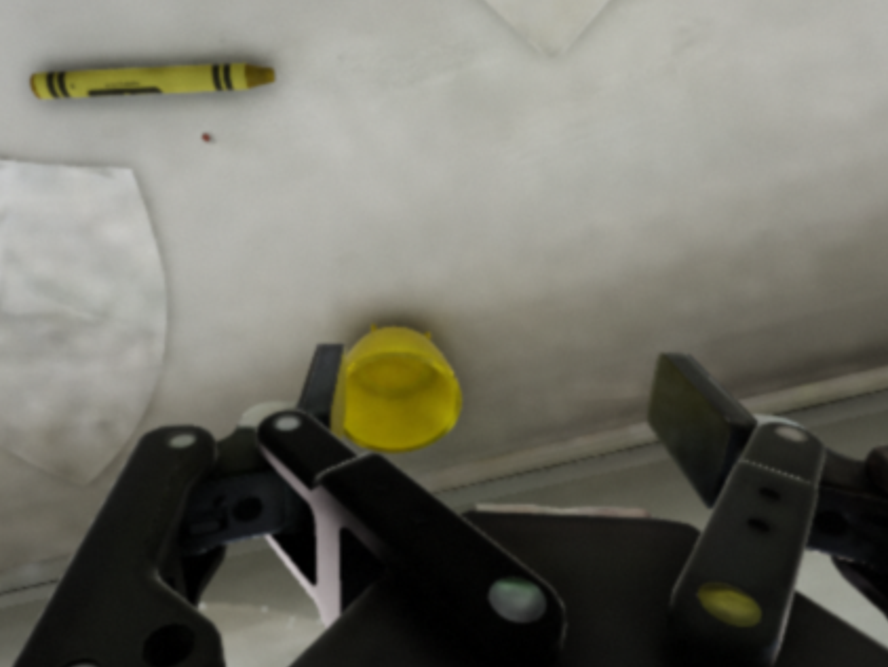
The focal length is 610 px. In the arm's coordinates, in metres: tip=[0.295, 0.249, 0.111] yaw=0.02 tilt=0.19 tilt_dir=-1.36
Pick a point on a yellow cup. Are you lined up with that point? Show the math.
Yellow cup: at (410, 404)
Going straight down, the gripper lands at: (452, 213)
Error right in the image: about -0.015 m
Error up in the image: about -0.098 m
Image right, in the arm's axes = (cos(yaw), sin(yaw)) = (cos(0.02), sin(0.02)) = (1.000, 0.020)
Image up, in the arm's axes = (-sin(yaw), cos(yaw)) = (-0.020, 1.000)
Move = error right * image right + error up * image up = -0.015 * (1.000, 0.020) + (-0.098) * (-0.020, 1.000) = (-0.013, -0.098) m
New position = tip + move = (0.295, 0.249) + (-0.013, -0.098) = (0.282, 0.151) m
Length of the move = sqrt((-0.013)^2 + (-0.098)^2) = 0.099 m
Lined up (within 0.02 m)? 0.099 >= 0.02, so no
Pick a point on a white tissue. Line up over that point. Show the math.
White tissue: at (22, 357)
Going straight down, the gripper lands at: (452, 213)
Error right in the image: about -0.202 m
Error up in the image: about -0.075 m
Image right, in the arm's axes = (cos(yaw), sin(yaw)) = (cos(0.02), sin(0.02)) = (1.000, 0.020)
Image up, in the arm's axes = (-sin(yaw), cos(yaw)) = (-0.020, 1.000)
Move = error right * image right + error up * image up = -0.202 * (1.000, 0.020) + (-0.075) * (-0.020, 1.000) = (-0.201, -0.079) m
New position = tip + move = (0.295, 0.249) + (-0.201, -0.079) = (0.094, 0.170) m
Length of the move = sqrt((-0.201)^2 + (-0.079)^2) = 0.216 m
Already lined up (within 0.02 m)? 0.216 >= 0.02, so no
